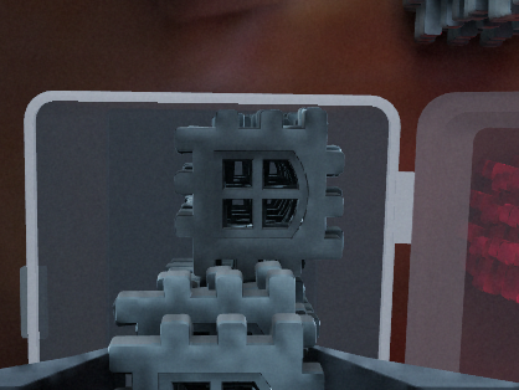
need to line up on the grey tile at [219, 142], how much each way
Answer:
right 0.1 centimeters and up 6.4 centimeters
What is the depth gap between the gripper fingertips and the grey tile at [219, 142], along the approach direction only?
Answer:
1.9 centimeters
